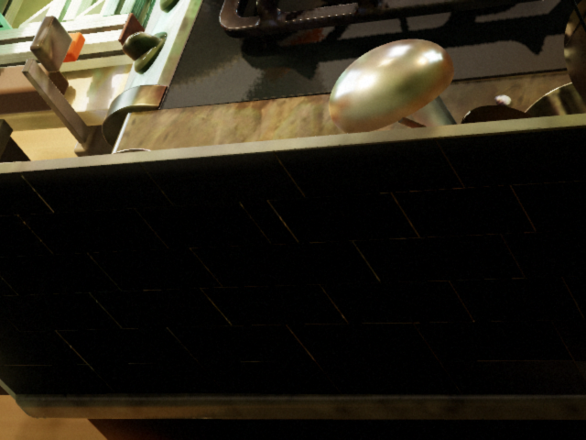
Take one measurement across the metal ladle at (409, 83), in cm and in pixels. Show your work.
Real span ~ 7.8 cm
Opposite edges: (332, 90), (452, 80)
Span in pixels = sqrt((452 - 332)**2 + (90 - 80)**2) = 120 px
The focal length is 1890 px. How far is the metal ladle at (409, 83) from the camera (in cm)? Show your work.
Distance = focal length * real span / span in pixels = 1890 * 7.8 / 120 = 122.8 cm
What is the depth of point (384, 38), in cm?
166.8
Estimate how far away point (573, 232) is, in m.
1.187
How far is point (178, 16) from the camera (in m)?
1.833
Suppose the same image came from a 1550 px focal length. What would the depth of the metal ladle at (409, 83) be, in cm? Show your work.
Distance = focal length * real span / span in pixels = 1550 * 7.8 / 120 = 100.8 cm
